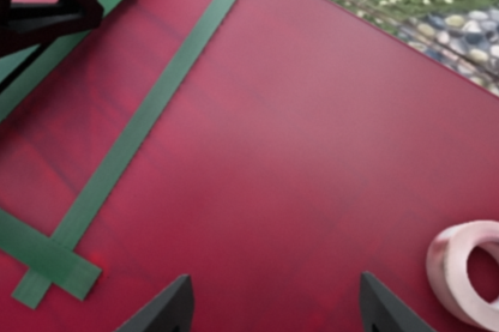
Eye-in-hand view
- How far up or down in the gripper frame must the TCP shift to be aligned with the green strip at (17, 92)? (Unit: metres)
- up 0.048 meters
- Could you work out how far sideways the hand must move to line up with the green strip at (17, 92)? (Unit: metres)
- left 0.160 meters
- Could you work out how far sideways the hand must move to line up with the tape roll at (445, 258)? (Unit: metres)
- right 0.073 meters
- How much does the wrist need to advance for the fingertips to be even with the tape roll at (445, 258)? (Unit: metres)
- 0.026 meters
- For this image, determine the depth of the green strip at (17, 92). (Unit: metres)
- 0.184 meters
